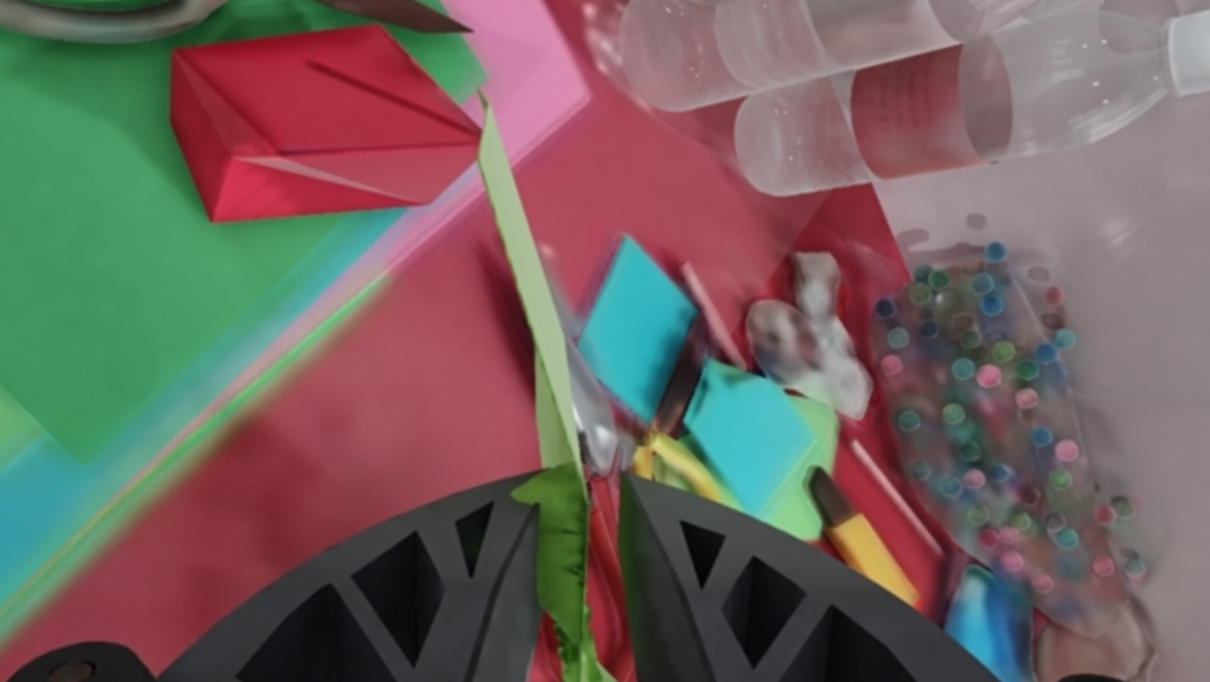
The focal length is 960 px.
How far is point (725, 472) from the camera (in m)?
0.503
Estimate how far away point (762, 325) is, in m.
0.527
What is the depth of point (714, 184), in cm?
51.2
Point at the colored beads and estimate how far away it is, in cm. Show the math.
Position in the image: (1017, 469)
Edges: (911, 484), (1079, 425)
Size in pixels = √((1079 - 911)² + (484 - 425)²) = 178 px
Physical size ≈ 12.5 cm
Distance from the camera = focal length × physical size / size in pixels = 960 × 12.5 / 178 = 67.4 cm
